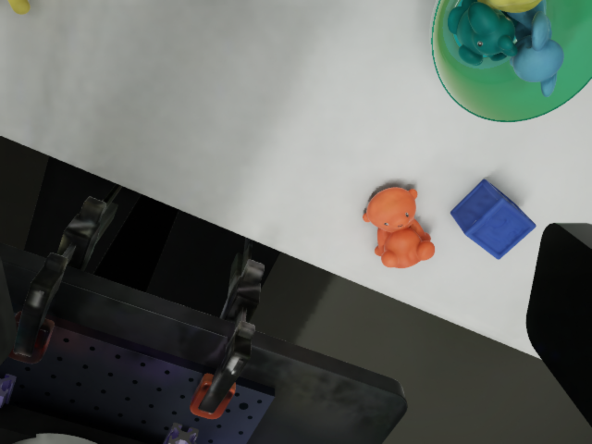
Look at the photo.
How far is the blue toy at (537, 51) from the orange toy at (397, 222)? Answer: approximately 20.5 centimetres
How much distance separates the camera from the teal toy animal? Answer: approximately 41.8 centimetres
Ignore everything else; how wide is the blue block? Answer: approximately 7.4 centimetres
